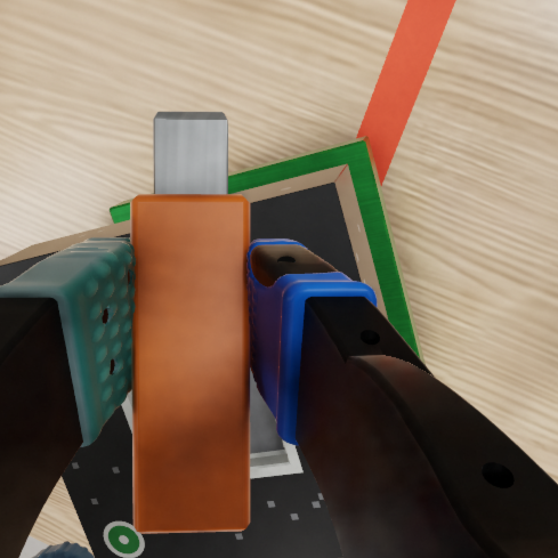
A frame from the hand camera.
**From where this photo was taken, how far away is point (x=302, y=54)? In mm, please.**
about 293 mm

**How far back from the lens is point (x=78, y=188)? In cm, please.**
about 34.0 cm

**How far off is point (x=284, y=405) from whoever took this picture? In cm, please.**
about 10.3 cm

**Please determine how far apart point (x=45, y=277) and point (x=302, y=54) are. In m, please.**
about 0.231 m

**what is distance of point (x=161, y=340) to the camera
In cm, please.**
about 10.8 cm

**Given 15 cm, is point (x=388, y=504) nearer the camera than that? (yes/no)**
yes

